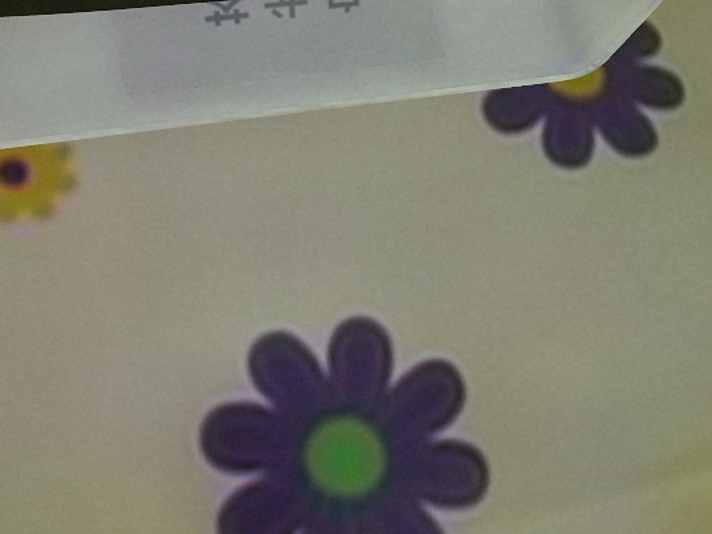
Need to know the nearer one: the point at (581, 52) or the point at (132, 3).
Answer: point at (132, 3)
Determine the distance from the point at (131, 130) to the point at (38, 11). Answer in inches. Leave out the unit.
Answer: 2.1
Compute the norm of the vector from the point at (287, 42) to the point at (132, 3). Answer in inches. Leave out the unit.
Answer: 2.6
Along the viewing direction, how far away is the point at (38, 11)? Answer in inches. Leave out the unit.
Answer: 6.4
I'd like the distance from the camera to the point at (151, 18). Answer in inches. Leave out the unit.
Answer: 8.7
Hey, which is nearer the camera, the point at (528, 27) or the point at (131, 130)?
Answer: point at (131, 130)
